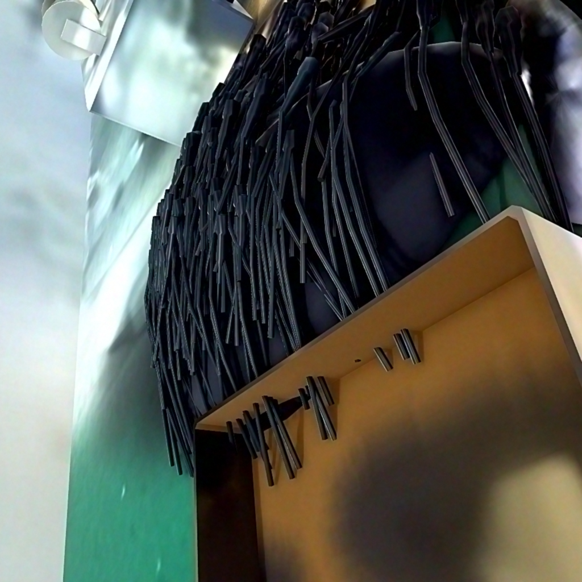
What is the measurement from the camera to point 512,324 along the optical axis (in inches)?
10.82

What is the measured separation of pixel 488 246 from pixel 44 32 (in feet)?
1.77

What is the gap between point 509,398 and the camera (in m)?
0.27

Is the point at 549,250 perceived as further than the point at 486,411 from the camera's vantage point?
No

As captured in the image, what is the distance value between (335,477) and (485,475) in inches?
4.22

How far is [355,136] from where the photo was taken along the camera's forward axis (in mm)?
334

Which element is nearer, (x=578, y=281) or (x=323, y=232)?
(x=578, y=281)

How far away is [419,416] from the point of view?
1.012 feet

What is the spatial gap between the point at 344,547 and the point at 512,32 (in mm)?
295

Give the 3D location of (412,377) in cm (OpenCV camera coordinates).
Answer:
(6.7, 4.7, 31.8)

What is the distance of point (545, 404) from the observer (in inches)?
9.94

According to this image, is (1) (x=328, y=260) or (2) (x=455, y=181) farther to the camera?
(1) (x=328, y=260)

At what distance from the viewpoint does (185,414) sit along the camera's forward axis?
0.46m

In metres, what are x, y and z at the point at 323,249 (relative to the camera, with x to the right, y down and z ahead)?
(0.019, -0.025, 0.342)

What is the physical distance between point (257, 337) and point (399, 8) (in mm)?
237

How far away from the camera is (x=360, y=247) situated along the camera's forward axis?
12.75 inches

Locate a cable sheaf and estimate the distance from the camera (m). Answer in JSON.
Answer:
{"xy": [436, 171], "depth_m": 0.309}

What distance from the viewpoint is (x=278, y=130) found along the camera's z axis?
14.63 inches
